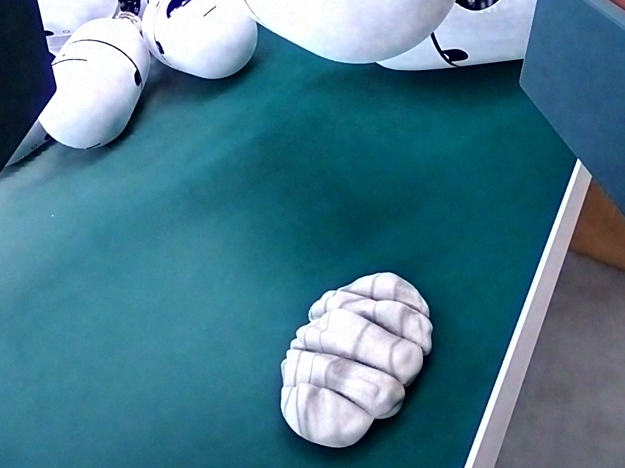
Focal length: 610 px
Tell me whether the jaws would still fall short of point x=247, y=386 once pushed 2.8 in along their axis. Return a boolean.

false

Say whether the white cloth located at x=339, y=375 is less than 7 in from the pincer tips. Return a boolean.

true

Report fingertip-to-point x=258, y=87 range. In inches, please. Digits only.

12.2

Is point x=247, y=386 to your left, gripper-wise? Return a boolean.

true

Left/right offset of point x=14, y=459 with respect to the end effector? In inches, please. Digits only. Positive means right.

-4.0

